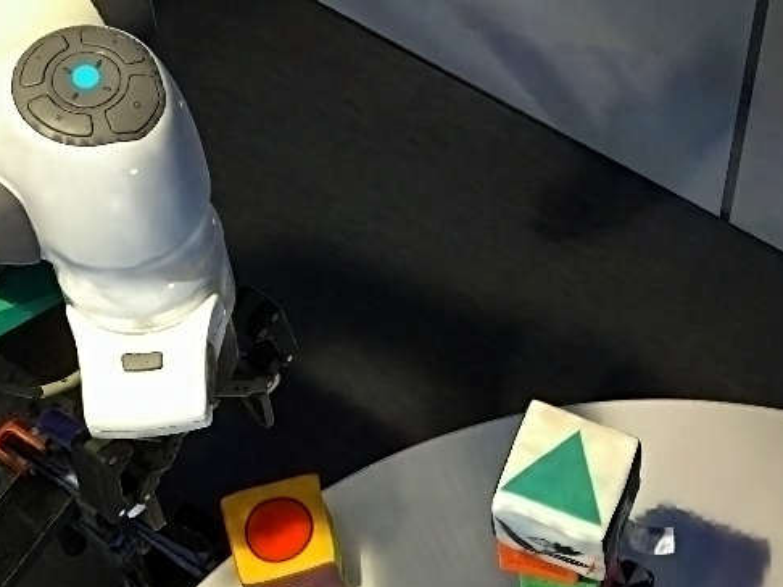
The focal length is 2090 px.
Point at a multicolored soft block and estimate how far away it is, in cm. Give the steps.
Pixel: (302, 547)
Edges: (233, 557), (335, 532)
Apparent size = sqrt((335 - 233)^2 + (557 - 532)^2) = 105 px
Physical size ≈ 8.0 cm
Distance = focal length * physical size / apparent size = 2090 * 8.0 / 105 = 159.2 cm
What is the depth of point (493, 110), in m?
2.68
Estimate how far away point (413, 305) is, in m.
2.58
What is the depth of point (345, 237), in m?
2.63
